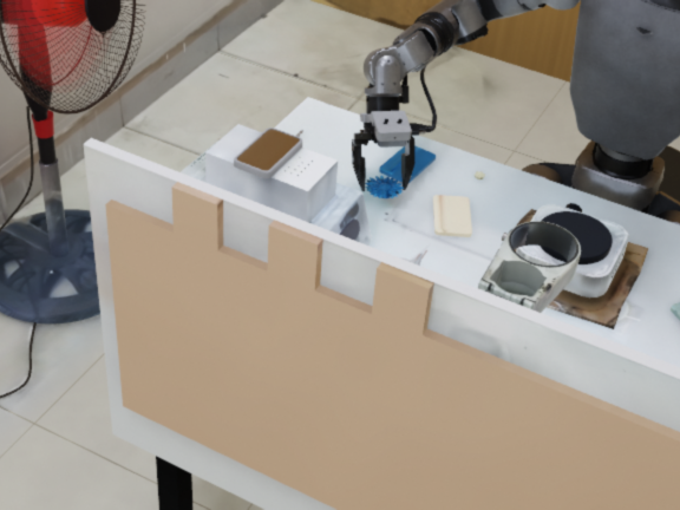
From this vantage point, how far off is the point at <452, 200>?
A: 3.1 m
B: 5.5 m
C: 1.7 m
Answer:
C
How far does the shallow rectangular tray located at <260, 161> lie from the point of view of this shot?
A: 10.9 m
B: 1.5 m
C: 3.0 m
D: 5.7 m
Answer:
B
I need to know which is nearer the camera, the cream slab located at <459, 226> or the point at <36, 118>.
A: the cream slab located at <459, 226>
B: the point at <36, 118>
Answer:
A
what depth is the grey appliance located at <514, 287> at
A: 2.2 m
B: 1.3 m
Answer:
B
Compute the depth of the blue flower located at <386, 185> in camera coordinates.
A: 1.0 m
B: 4.8 m
C: 2.9 m
D: 1.7 m
Answer:
D
